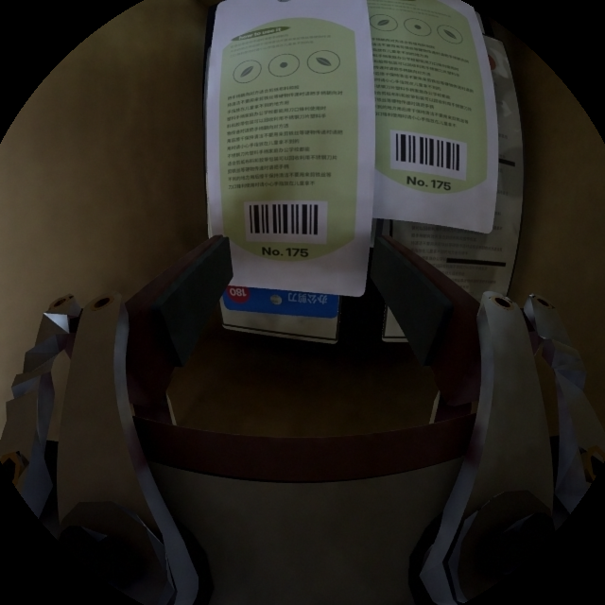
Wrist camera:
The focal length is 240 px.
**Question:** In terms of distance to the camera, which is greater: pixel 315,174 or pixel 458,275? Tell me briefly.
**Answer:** I think pixel 458,275.

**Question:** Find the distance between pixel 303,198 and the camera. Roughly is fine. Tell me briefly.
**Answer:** 10 centimeters, roughly.

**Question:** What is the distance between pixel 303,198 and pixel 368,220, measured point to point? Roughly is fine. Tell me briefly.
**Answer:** The distance is about 3 centimeters.

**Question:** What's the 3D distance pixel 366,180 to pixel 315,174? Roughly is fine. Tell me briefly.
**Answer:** Close to 2 centimeters.

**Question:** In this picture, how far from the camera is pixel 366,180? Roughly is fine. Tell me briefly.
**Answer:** Looks like 9 centimeters.

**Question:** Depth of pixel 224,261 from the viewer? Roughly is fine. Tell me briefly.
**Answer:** That's 9 centimeters.

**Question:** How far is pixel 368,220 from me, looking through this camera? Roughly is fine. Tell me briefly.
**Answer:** It's roughly 10 centimeters from the lens.

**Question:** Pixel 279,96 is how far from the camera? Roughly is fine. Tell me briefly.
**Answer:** It's 8 centimeters away.

